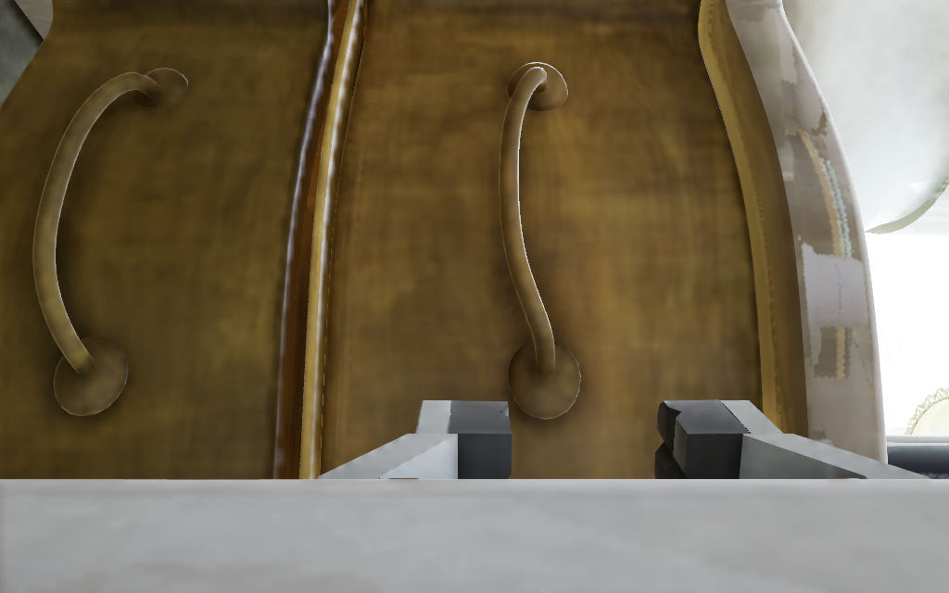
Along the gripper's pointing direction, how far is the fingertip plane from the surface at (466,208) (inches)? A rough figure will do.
3 inches
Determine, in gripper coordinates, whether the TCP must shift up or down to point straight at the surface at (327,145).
up
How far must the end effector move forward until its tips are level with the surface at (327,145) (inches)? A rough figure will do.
3 inches
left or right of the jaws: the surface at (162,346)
left
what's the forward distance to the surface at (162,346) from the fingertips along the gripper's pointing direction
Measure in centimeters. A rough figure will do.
6 centimeters
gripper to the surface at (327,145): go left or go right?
left
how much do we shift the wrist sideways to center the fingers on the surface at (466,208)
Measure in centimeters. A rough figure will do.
left: 2 centimeters
